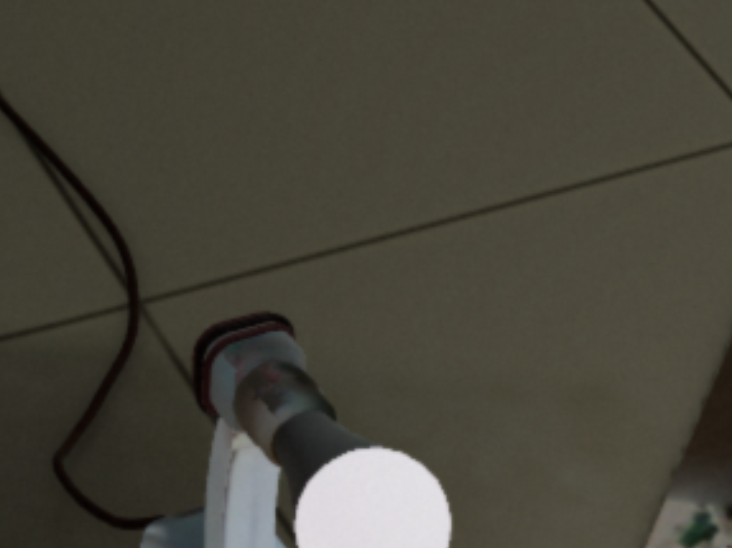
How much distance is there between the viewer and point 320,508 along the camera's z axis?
5.736ft

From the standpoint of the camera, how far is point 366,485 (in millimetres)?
1743

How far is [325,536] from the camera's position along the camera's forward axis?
1.75m

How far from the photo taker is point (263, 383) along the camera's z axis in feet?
6.03

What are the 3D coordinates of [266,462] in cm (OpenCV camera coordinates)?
(-4.7, 9.0, 191.6)

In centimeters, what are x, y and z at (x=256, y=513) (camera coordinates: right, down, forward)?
(-5.3, 11.6, 194.0)

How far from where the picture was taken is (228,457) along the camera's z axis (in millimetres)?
1900

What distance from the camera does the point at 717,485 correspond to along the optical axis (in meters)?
2.16

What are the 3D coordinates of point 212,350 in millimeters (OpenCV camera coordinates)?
(-71, 35, 1859)

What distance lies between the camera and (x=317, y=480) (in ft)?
5.77

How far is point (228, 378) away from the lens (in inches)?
72.91

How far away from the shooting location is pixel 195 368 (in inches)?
73.57
